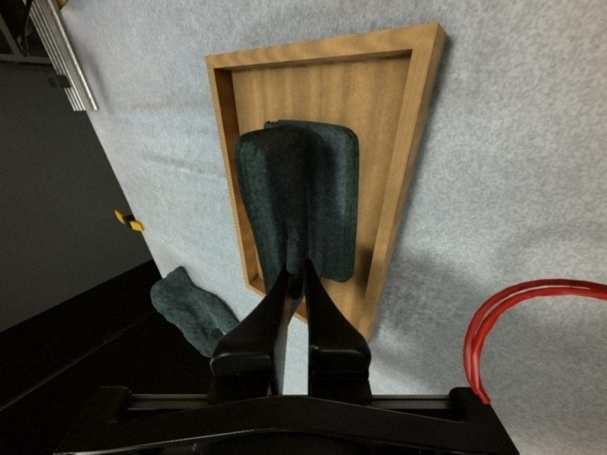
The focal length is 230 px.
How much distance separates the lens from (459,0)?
10.4 cm

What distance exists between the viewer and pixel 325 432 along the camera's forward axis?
0.060 meters

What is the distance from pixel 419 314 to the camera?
7.39 inches

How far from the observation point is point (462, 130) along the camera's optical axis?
0.123 m

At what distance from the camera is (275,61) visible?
0.463 feet

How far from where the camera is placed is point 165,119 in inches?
11.41

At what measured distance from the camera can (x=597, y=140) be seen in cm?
9.8

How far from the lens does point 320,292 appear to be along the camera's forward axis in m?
0.118

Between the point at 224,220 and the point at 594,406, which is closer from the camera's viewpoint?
the point at 594,406

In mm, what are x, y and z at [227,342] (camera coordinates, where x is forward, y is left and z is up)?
(83, 28, -42)

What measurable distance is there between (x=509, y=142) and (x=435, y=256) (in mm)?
79

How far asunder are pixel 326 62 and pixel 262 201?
97mm

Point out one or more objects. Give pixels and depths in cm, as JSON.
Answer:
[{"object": "wooden tray wall", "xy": [406, 158], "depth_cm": 12.0}, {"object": "crumpled dark green towel", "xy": [201, 304], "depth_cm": 46.0}, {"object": "folded dark green towel", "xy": [303, 166], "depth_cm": 15.0}]

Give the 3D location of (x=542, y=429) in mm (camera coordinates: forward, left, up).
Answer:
(167, -175, -148)

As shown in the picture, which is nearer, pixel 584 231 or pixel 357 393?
pixel 357 393

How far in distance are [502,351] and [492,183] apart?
0.402ft

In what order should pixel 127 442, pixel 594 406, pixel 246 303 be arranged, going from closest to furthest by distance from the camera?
pixel 127 442
pixel 594 406
pixel 246 303

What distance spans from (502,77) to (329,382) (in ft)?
0.512
